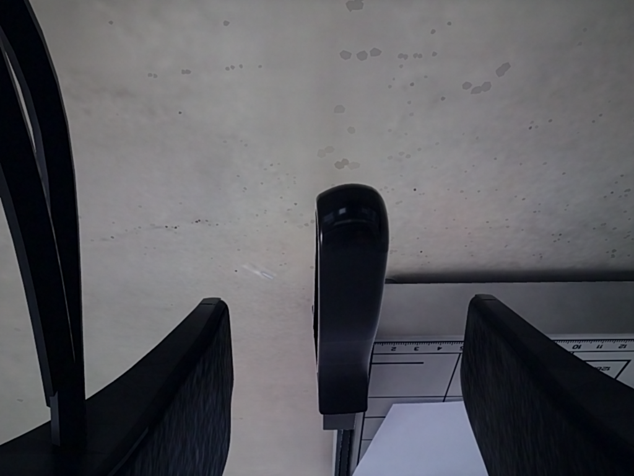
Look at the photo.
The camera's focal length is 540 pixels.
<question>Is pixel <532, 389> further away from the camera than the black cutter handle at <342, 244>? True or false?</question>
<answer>False</answer>
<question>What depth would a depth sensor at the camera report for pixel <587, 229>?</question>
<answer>235mm</answer>
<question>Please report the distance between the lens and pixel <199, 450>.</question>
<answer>90mm</answer>
